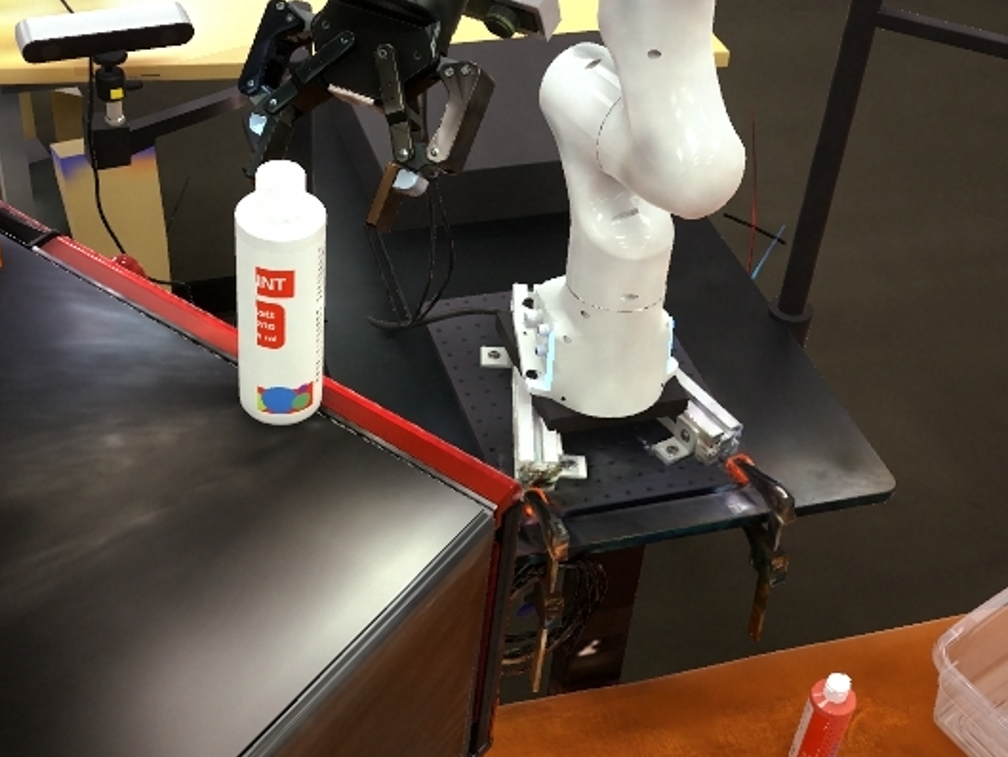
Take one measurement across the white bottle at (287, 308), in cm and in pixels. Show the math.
Physical size ≈ 4.8 cm
Edges: (238, 308), (323, 308)
Apparent size = 323 − 238 = 85 px
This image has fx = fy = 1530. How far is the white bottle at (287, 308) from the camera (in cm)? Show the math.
Depth = focal length × physical size ÷ apparent size = 1530 × 4.8 ÷ 85 = 86.4 cm
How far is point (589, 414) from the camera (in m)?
1.727
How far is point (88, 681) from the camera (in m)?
0.769
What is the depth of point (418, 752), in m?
0.949
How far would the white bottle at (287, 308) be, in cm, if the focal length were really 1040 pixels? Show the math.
Depth = focal length × physical size ÷ apparent size = 1040 × 4.8 ÷ 85 = 58.7 cm
